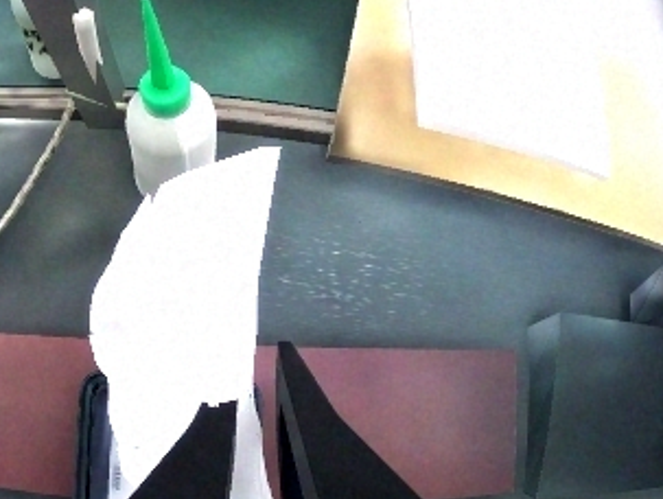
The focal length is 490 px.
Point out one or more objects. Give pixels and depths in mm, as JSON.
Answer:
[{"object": "white tissue", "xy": [158, 353], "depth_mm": 108}]

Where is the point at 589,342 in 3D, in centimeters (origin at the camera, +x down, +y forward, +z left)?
(6.9, 35.7, -21.2)

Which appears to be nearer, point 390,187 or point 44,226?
point 44,226

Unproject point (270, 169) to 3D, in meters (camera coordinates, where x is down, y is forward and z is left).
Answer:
(-0.019, 0.113, 0.014)

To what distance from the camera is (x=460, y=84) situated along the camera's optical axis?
397 millimetres

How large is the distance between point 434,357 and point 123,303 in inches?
10.07

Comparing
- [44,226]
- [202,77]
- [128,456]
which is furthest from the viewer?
[202,77]

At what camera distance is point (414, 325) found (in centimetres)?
35.5

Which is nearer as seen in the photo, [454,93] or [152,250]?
[152,250]

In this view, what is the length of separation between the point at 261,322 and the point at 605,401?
28.6 centimetres

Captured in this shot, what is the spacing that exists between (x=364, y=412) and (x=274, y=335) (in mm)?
81

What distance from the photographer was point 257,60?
395mm

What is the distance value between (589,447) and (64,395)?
1.299ft

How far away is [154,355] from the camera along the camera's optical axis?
109 millimetres

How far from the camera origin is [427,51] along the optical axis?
1.318 feet

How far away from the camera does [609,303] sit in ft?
1.306

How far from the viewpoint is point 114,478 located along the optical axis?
0.795 feet

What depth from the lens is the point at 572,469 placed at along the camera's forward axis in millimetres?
333
